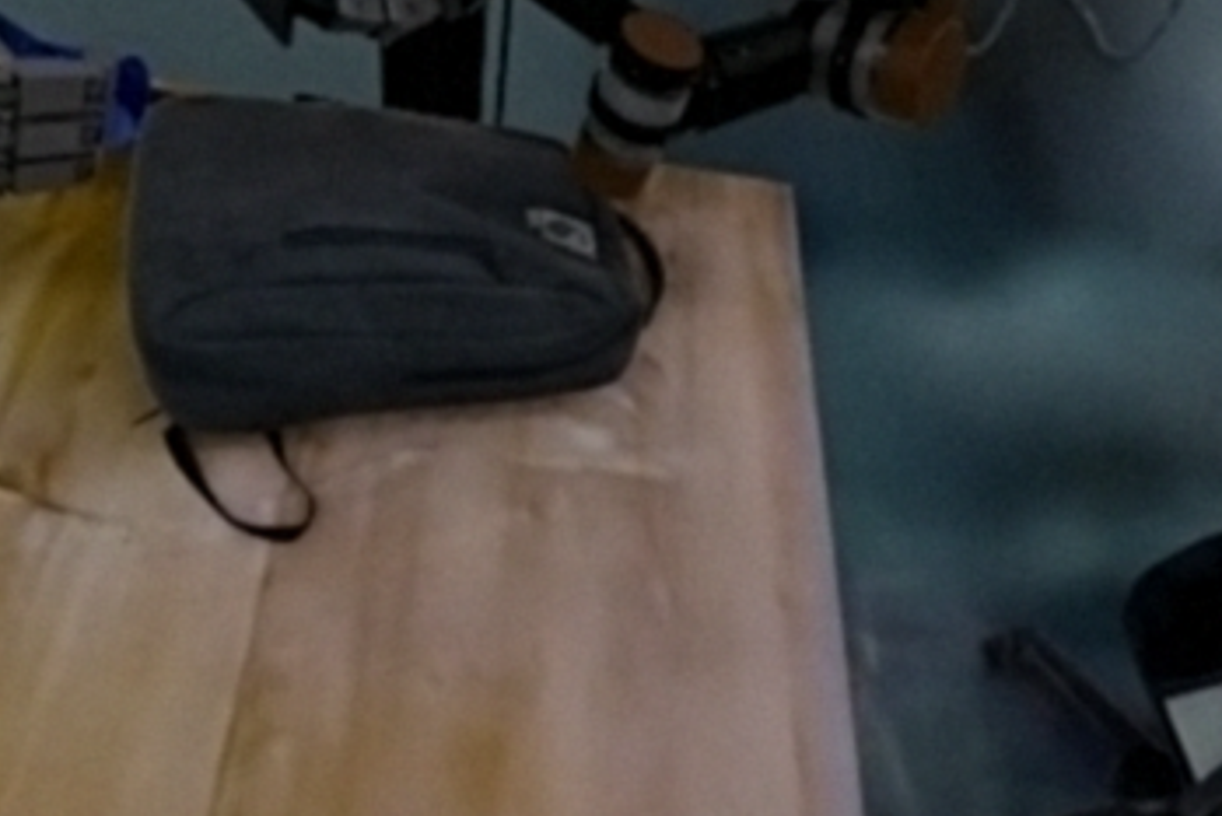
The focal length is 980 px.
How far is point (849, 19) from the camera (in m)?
0.852
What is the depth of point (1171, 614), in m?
1.255
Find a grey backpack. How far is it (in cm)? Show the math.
Position in the image: (351, 246)
Edge pixels: (126, 308), (636, 347)
Size in the image = sqrt((636 - 126)^2 + (347 - 308)^2) = 511 px
Physical size ≈ 41.2 cm
Depth = focal length * physical size / size in the image = 980 * 41.2 / 511 = 79.0 cm
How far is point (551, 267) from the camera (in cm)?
84.2
